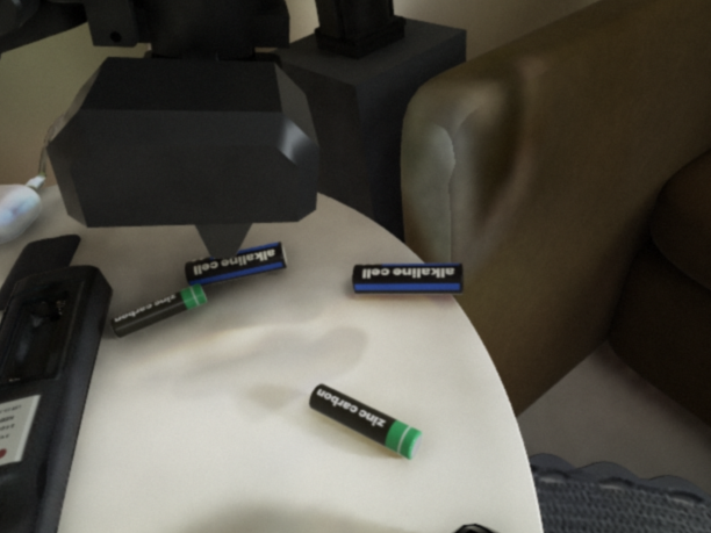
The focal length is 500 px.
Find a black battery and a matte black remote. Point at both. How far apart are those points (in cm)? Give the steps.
Black battery: pixel (238, 268), depth ≈ 24.9 cm
Matte black remote: pixel (28, 354), depth ≈ 22.9 cm
Gap in the image plane ≈ 9.9 cm
Depth gap = 24.9 - 22.9 = 2.0 cm
Total distance = sqrt(gap in the image plane^2 + depth gap^2) = sqrt(9.9^2 + 2.0^2) = 10.1 cm
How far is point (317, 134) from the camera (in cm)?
50.5
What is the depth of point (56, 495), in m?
0.177
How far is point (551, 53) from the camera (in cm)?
41.3
